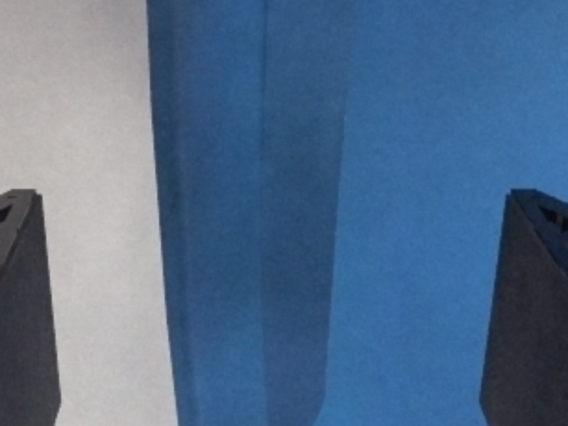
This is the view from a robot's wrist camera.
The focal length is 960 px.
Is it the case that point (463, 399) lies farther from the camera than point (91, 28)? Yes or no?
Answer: Yes.
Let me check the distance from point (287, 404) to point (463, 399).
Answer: Around 123 mm.
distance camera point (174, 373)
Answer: Around 115 mm.
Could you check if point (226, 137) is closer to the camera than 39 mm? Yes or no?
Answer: No.
